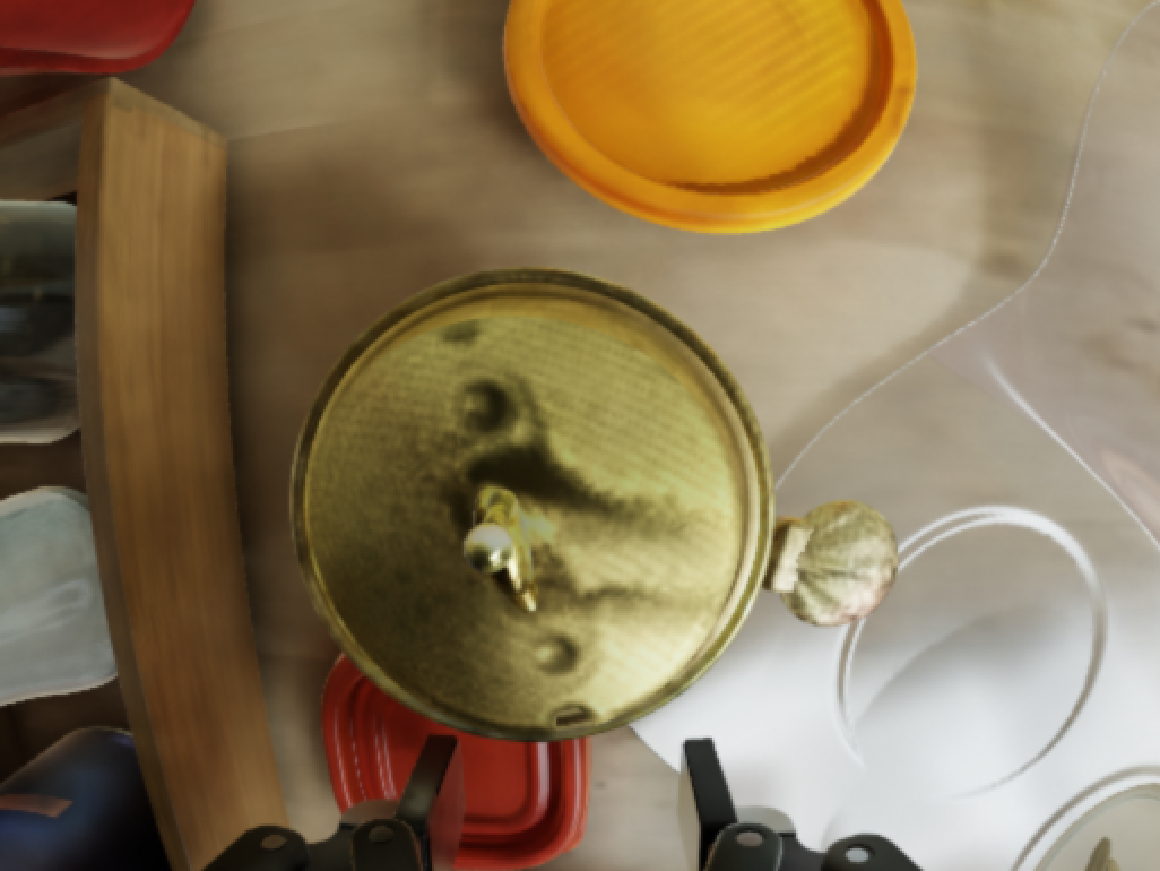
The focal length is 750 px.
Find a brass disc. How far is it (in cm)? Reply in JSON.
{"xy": [471, 483], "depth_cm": 9.5}
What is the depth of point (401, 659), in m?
0.10
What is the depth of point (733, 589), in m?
0.11
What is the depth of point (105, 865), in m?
0.13
